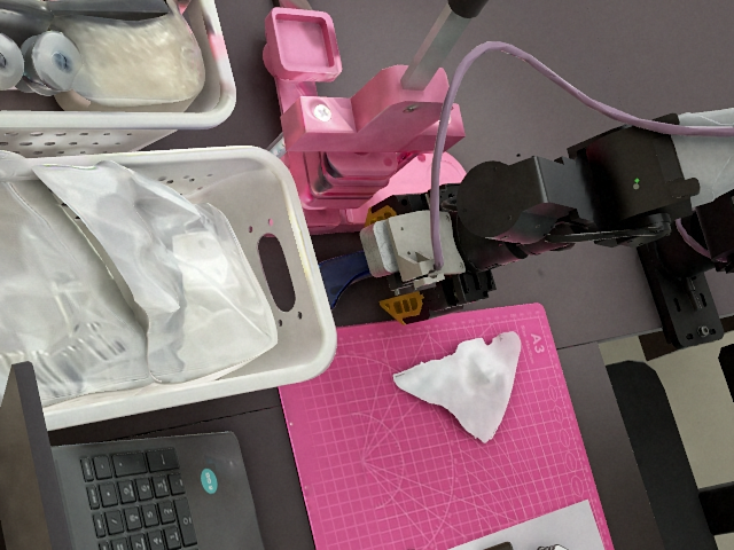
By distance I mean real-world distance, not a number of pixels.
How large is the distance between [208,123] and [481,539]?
0.429 meters

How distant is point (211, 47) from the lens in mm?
843

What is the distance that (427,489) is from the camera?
3.110ft

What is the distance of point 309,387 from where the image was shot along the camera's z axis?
0.924m

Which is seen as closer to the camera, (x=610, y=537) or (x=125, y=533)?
(x=125, y=533)

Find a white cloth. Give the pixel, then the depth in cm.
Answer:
(475, 380), 98.6 cm

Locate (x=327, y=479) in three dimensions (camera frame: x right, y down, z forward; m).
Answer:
(-0.033, 0.168, 0.906)

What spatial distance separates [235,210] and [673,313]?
0.508m

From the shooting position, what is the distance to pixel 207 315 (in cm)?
78.1

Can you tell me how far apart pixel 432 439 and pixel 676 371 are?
1.335 metres

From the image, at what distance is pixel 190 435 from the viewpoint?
2.683ft

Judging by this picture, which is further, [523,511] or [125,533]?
[523,511]

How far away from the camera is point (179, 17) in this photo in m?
0.845

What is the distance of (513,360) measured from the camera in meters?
1.027

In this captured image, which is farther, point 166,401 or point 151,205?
point 151,205

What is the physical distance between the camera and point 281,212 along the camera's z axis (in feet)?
2.734

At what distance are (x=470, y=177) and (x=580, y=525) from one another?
382 millimetres

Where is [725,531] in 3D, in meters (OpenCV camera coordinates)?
(0.472, 0.338, 1.450)
